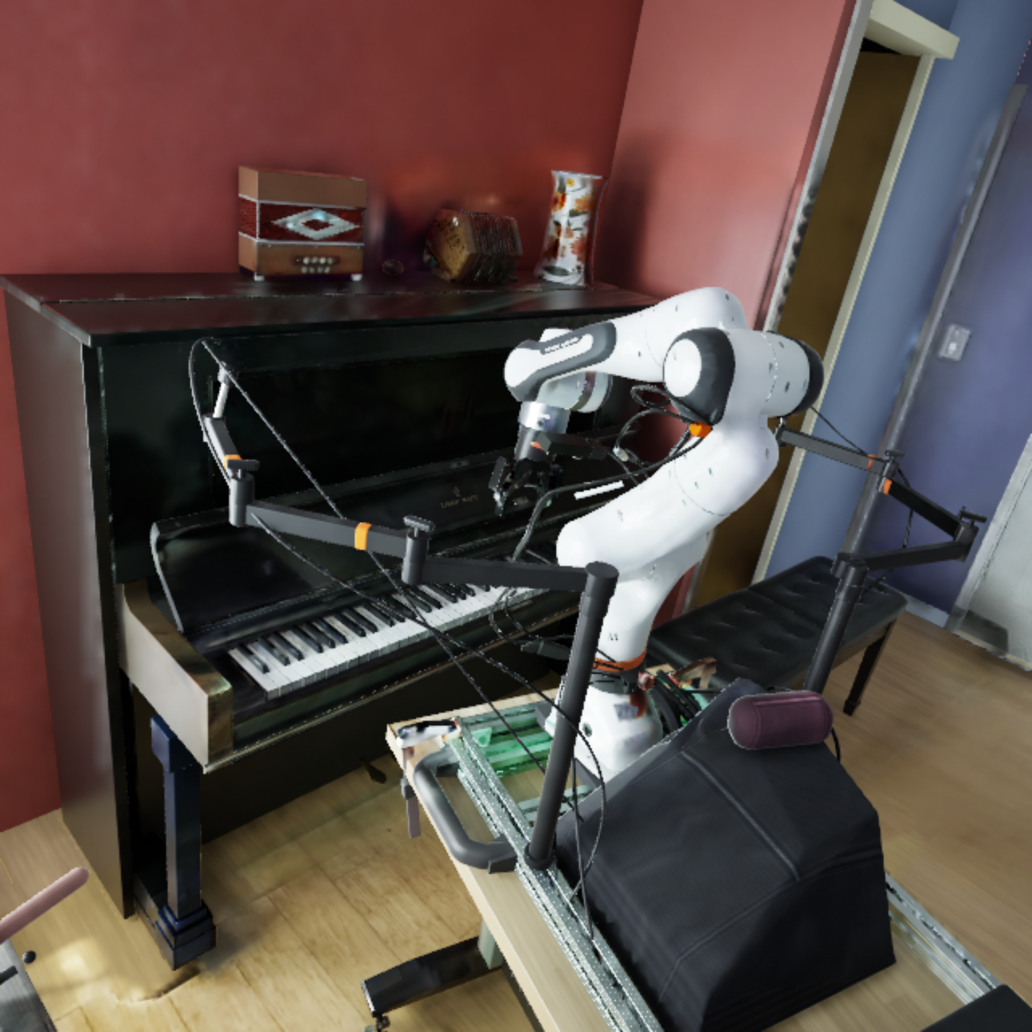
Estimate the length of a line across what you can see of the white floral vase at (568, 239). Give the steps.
Real span ≈ 28.2 cm
Endpoints: (562, 283), (579, 172)
Span in the image = √((579 - 562)² + (283 - 172)²) = 112 px
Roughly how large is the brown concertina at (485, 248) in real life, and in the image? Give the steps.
Real span ≈ 23.7 cm
Endpoints: (427, 244), (522, 251)
Span in the image = √((522 - 427)² + (251 - 244)²) = 95 px
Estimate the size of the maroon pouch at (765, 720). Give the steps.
Real span ≈ 14.6 cm
Endpoints: (727, 724), (833, 715)
Span in the image = √((833 - 727)² + (724 - 715)²) = 106 px
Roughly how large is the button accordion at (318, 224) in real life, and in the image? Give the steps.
Real span ≈ 25.7 cm
Endpoints: (240, 222), (362, 226)
Span in the image = √((362 - 240)² + (226 - 222)²) = 122 px
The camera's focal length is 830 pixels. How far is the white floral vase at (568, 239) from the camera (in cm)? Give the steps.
Distance = focal length × real span / span in the image = 830 × 28.2 / 112 = 209.0 cm
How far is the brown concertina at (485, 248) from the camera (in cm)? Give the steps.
Distance = focal length × real span / span in the image = 830 × 23.7 / 95 = 207.1 cm
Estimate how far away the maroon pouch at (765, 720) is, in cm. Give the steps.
Distance = focal length × real span / span in the image = 830 × 14.6 / 106 = 114.3 cm
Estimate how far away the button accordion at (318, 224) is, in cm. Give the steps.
Distance = focal length × real span / span in the image = 830 × 25.7 / 122 = 174.8 cm
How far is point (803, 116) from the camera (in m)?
2.07
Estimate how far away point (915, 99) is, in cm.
247.4
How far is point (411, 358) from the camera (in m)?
1.74
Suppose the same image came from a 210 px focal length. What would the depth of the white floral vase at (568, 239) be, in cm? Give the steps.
Distance = focal length × real span / span in the image = 210 × 28.2 / 112 = 52.9 cm
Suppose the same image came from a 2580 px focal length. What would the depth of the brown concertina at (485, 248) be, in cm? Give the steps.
Distance = focal length × real span / span in the image = 2580 × 23.7 / 95 = 643.6 cm
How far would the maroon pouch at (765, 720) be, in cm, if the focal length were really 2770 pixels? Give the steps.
Distance = focal length × real span / span in the image = 2770 × 14.6 / 106 = 381.5 cm
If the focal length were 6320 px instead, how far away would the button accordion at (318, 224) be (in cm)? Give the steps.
Distance = focal length × real span / span in the image = 6320 × 25.7 / 122 = 1331.3 cm
